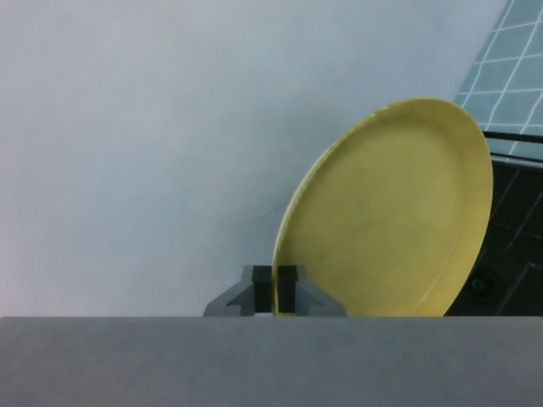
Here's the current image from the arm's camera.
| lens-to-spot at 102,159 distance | 20.9 centimetres |
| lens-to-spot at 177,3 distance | 19.5 centimetres |
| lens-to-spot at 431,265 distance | 20.7 centimetres |
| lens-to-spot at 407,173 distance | 16.4 centimetres |
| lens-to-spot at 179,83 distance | 21.5 centimetres |
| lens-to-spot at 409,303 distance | 20.6 centimetres |
